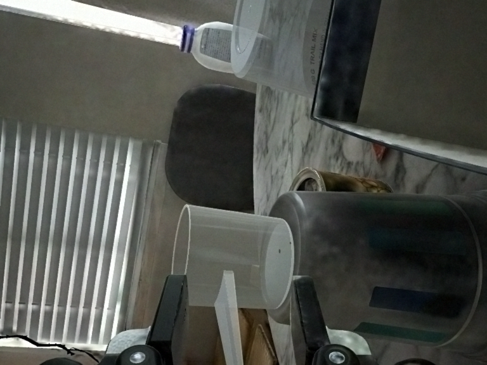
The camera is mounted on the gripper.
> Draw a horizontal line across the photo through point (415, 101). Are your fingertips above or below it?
In the photo, the fingertips are below point (415, 101).
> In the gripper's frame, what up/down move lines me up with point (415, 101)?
The gripper should go 1.9 inches up.
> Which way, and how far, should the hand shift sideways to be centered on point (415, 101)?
Around 3.5 inches right.
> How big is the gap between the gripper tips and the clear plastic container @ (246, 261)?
Close to 1.4 inches.
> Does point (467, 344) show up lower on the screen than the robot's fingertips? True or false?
True.
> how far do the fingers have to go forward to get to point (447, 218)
Estimated 2.5 inches.
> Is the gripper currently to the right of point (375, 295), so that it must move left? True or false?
False
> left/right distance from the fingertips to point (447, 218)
3.9 inches right or so.
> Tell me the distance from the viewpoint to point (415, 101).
Close to 9.7 inches.
